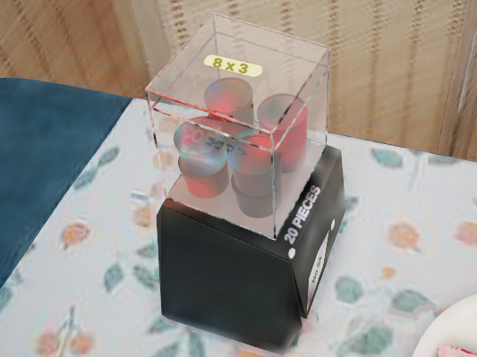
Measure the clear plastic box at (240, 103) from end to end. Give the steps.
Actual size ≈ 13.9 cm
Edges: (199, 211), (270, 28)
Size in the image = √((270 − 199)² + (211 − 28)²) = 196 px
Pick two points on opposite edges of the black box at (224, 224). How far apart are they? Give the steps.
Actual size ≈ 13.5 cm
Edges: (162, 204), (328, 258)
Size in the image = √((328 − 162)² + (258 − 204)²) = 175 px
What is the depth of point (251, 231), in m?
0.462
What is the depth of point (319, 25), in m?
0.887
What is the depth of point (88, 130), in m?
0.639
